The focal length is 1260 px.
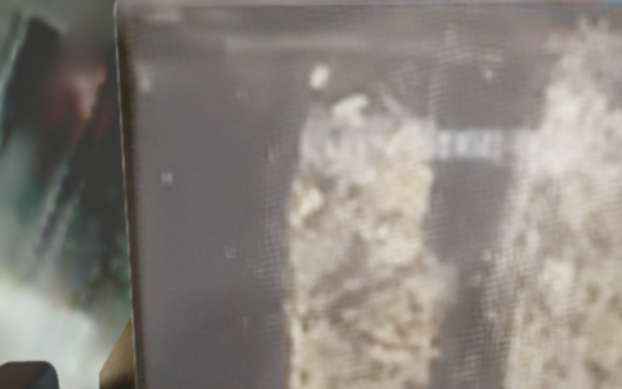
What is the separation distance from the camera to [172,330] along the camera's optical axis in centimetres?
11.0

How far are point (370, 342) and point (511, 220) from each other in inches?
0.64

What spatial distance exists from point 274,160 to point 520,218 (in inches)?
0.84

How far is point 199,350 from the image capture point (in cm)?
11.0

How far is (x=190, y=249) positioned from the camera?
108 millimetres

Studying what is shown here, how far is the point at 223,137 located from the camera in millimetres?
106

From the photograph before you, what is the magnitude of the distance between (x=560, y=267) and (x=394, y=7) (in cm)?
2.6

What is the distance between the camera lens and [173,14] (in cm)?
10.4

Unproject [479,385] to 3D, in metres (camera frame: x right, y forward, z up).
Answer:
(0.015, 0.109, -0.017)

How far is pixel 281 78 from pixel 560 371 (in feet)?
0.115

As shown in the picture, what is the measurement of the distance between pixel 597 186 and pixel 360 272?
2.1 centimetres

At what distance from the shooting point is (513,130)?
0.342ft

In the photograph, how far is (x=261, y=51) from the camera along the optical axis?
0.104 meters

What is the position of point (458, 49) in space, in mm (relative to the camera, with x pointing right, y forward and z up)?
(12, 103, 12)

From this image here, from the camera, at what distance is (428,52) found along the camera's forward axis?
103 mm

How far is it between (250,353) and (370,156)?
20mm

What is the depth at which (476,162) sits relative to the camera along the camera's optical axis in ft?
0.344

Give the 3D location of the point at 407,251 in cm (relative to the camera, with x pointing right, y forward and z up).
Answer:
(0.8, 10.7, -0.5)
